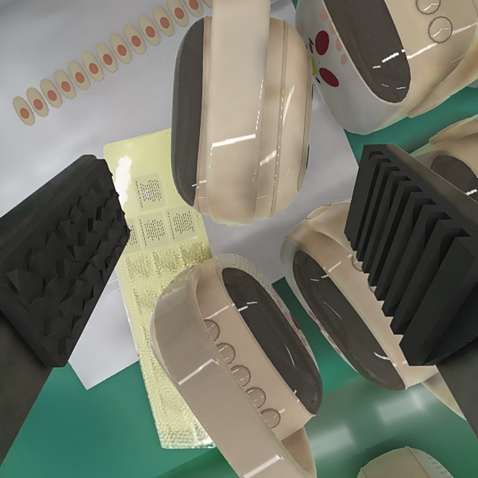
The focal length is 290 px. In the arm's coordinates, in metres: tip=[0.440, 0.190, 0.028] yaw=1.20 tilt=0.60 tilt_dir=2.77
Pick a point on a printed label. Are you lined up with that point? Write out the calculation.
Printed label: pixel (154, 222)
Going straight down, the gripper lands at: (241, 206)
Offset right in the picture ≈ -0.068 m
Offset up in the picture ≈ -0.005 m
Picture right, in the arm's axes = (cos(yaw), sin(yaw)) = (cos(1.20), sin(1.20)) = (0.362, 0.932)
Picture up, in the arm's axes = (-sin(yaw), cos(yaw)) = (-0.932, 0.362)
Move = offset right × picture right + offset up × picture up = -0.068 × (0.362, 0.932) + (-0.005) × (-0.932, 0.362) = (-0.020, -0.065) m
Target = tip + move = (0.440, 0.190) + (-0.020, -0.065) = (0.420, 0.125) m
Length of the move = √((-0.020)² + (-0.065)²) = 0.068 m
Lined up (within 0.02 m)? 0.068 ≥ 0.02, so no
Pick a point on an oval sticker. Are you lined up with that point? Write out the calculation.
Oval sticker: pixel (63, 77)
Going straight down, the gripper lands at: (241, 206)
Offset right in the picture ≈ -0.135 m
Offset up in the picture ≈ 0.108 m
Picture right, in the arm's axes = (cos(yaw), sin(yaw)) = (cos(1.20), sin(1.20)) = (0.362, 0.932)
Picture up, in the arm's axes = (-sin(yaw), cos(yaw)) = (-0.932, 0.362)
Move = offset right × picture right + offset up × picture up = -0.135 × (0.362, 0.932) + 0.108 × (-0.932, 0.362) = (-0.150, -0.087) m
Target = tip + move = (0.440, 0.190) + (-0.150, -0.087) = (0.290, 0.103) m
Length of the move = √((-0.150)² + (-0.087)²) = 0.173 m
Lined up (within 0.02 m)? 0.173 ≥ 0.02, so no
